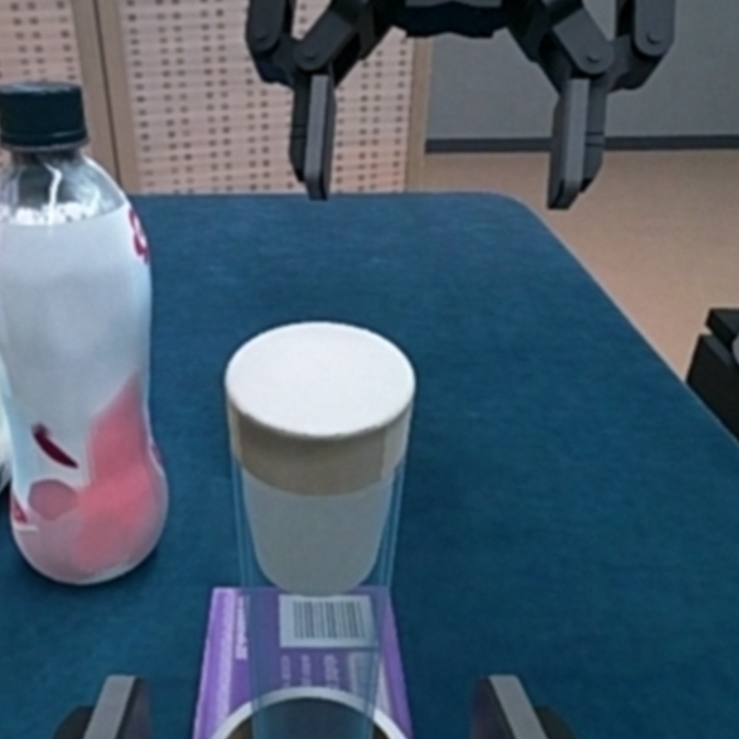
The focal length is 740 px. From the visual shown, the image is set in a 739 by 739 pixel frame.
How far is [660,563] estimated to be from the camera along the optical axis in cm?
36.1

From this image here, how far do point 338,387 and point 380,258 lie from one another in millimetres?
629

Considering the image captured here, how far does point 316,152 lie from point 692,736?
0.25 meters

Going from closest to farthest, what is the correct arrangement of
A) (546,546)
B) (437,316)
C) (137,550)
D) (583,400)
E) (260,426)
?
(260,426), (137,550), (546,546), (583,400), (437,316)

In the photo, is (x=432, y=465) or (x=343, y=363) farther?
(x=432, y=465)

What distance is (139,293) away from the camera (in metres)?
0.28

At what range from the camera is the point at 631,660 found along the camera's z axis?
0.31m

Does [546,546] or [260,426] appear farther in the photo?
[546,546]

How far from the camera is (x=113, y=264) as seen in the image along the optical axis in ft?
0.85

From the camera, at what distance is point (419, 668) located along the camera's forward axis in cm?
29.8

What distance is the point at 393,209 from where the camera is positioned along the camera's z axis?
2.738 ft

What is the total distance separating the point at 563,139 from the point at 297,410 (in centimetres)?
20.4

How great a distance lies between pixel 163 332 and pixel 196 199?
34.8cm

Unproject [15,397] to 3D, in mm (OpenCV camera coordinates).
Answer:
(-136, 11, 271)

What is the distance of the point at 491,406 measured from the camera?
18.78 inches

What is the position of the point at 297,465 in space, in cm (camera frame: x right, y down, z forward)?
(-0.7, 1.0, 7.5)

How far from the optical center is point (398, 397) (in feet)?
0.26

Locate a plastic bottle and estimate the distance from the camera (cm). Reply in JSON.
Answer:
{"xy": [56, 282], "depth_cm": 24.8}
